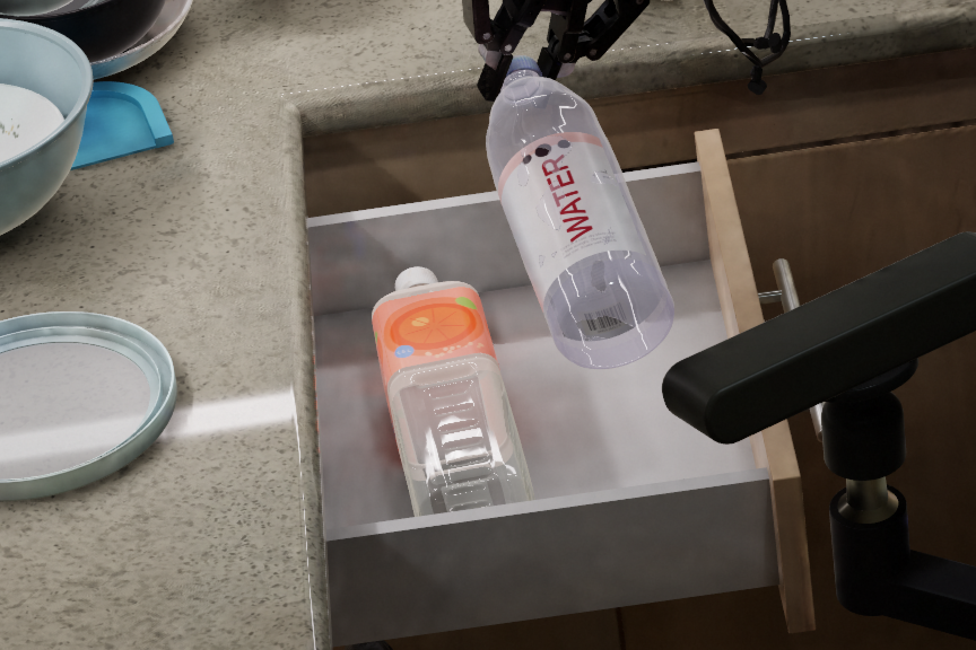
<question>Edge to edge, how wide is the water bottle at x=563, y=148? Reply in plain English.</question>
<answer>The width of the water bottle at x=563, y=148 is 0.08 m.</answer>
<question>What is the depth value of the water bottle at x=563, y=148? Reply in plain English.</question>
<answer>The water bottle at x=563, y=148 is at a depth of 2.42 m.</answer>
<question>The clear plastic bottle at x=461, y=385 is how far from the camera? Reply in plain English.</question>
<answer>The clear plastic bottle at x=461, y=385 sits 2.47 m from the camera.</answer>
